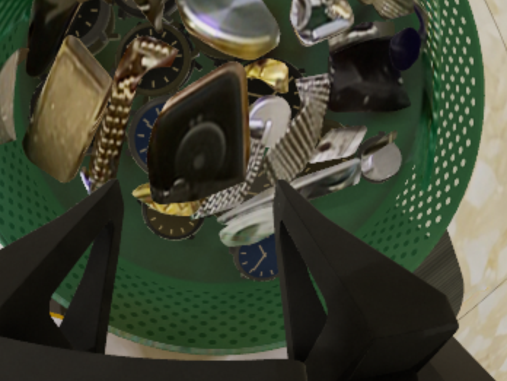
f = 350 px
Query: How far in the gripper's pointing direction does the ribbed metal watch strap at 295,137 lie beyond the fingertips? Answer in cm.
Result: 4.3 centimetres
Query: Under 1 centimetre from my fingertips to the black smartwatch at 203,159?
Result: no
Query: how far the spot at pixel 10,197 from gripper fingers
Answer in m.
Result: 0.091 metres
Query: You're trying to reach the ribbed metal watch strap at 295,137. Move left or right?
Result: right
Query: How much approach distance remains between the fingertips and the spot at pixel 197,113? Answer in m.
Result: 0.033 metres
